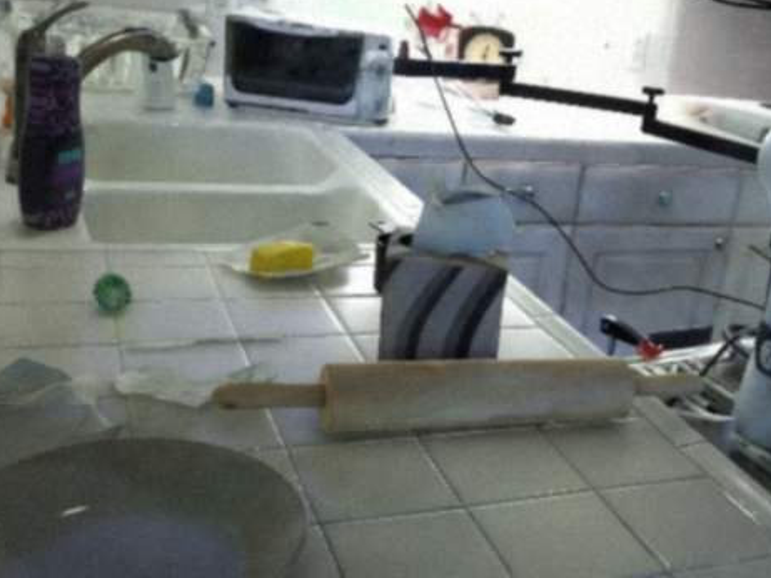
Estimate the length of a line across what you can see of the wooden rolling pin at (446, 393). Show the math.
Real size ≈ 44.5 cm
Endpoints: (210, 401), (703, 385)
Apparent size = sqrt((703 - 210)^2 + (401 - 385)^2) = 493 px
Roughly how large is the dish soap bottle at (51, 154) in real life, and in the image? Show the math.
Real size ≈ 23.3 cm
Endpoints: (51, 35), (51, 230)
Apparent size = 230 - 35 = 195 px
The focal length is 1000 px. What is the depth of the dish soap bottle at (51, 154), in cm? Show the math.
Depth = focal length * real size / apparent size = 1000 * 23.3 / 195 = 119.5 cm
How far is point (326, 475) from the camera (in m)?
0.765
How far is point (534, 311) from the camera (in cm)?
117.8
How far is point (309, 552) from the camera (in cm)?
66.8
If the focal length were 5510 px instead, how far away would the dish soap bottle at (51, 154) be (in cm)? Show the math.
Depth = focal length * real size / apparent size = 5510 * 23.3 / 195 = 658.4 cm
